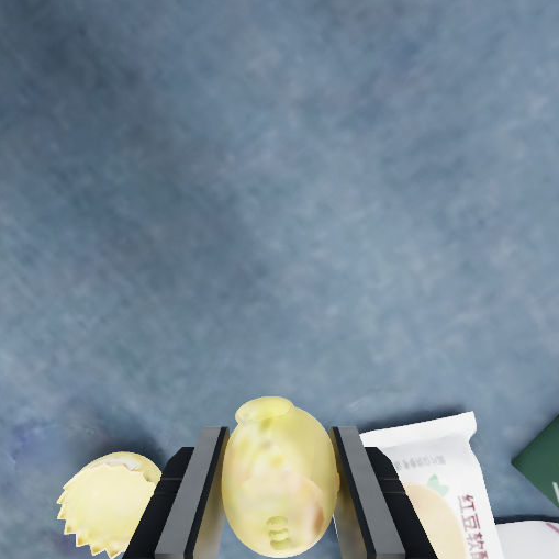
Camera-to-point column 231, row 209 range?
142 millimetres
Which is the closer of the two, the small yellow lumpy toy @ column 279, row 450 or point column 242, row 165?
The small yellow lumpy toy @ column 279, row 450
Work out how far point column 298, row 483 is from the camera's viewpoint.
69 millimetres
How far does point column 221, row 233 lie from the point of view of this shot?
144 millimetres
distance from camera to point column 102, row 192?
141 millimetres
